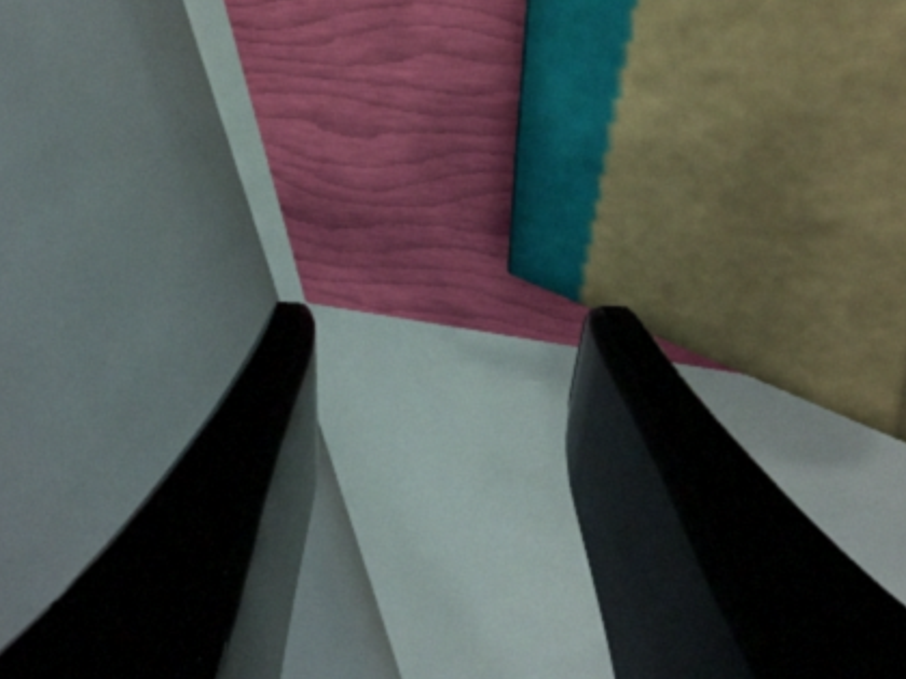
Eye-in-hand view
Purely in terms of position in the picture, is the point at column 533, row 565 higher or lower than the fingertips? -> In the picture, the point at column 533, row 565 appears lower than the fingertips.
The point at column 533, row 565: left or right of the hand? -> From what I can see, right.
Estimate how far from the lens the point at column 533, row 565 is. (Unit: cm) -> The camera is 33 centimeters from the point at column 533, row 565.
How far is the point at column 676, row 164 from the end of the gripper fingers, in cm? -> The gap is 5 centimeters.
